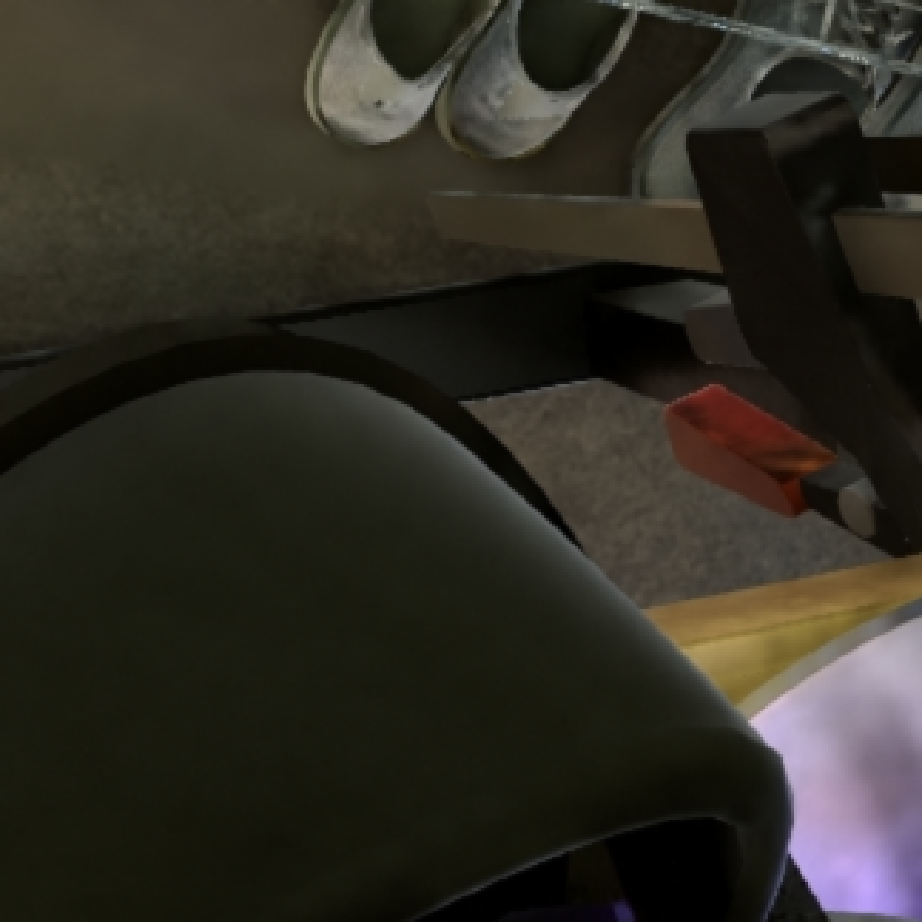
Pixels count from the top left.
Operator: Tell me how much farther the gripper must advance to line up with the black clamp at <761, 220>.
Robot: about 185 mm
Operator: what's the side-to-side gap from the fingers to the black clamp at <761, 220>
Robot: right: 55 mm
